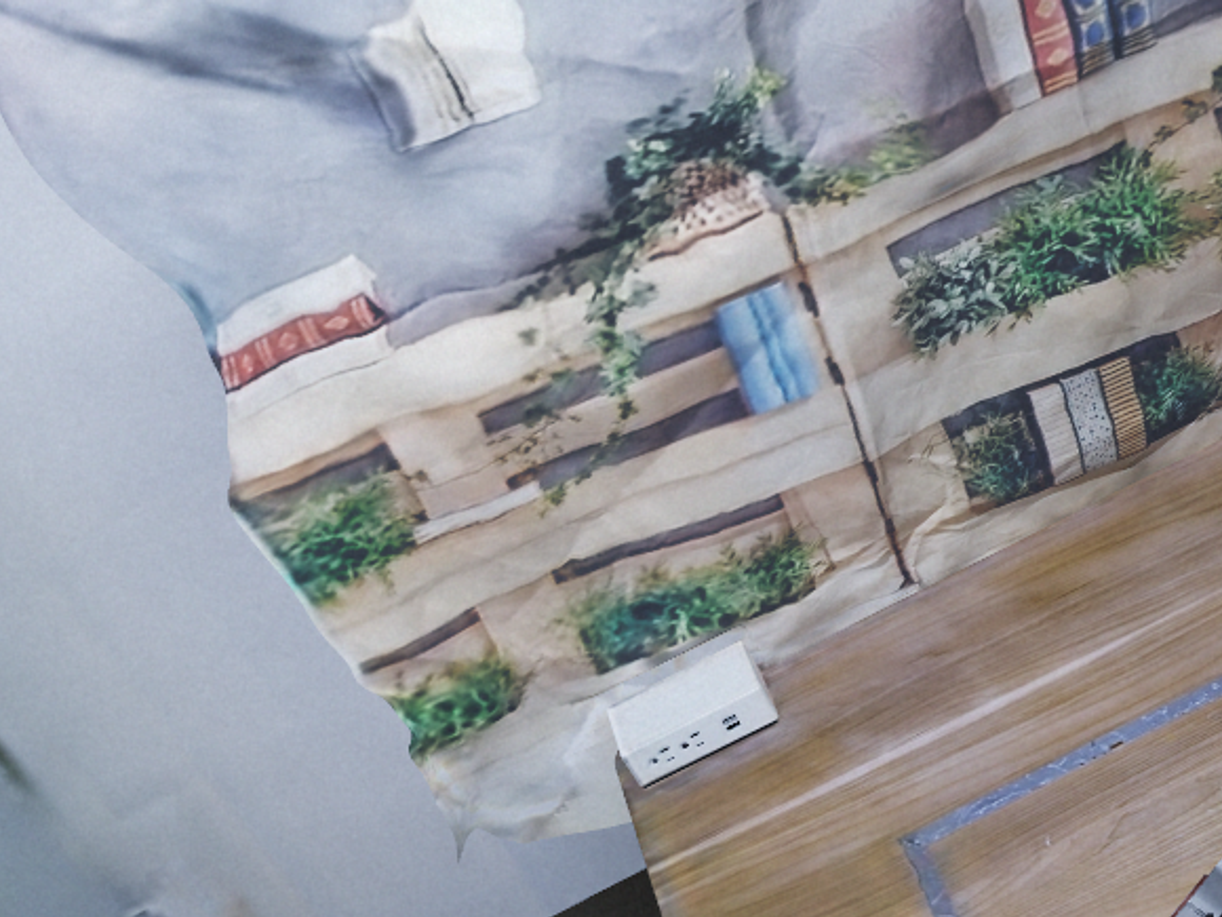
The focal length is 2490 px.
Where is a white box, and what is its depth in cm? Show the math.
Pixel: (654, 736)
Opposite edges: (619, 751), (762, 679)
Size in the image = √((762 - 619)² + (751 - 679)²) = 160 px
Real size ≈ 14.2 cm
Depth = focal length × real size / size in the image = 2490 × 14.2 / 160 = 221.0 cm
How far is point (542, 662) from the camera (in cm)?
220.6
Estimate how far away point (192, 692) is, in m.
3.072
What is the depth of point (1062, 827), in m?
1.997
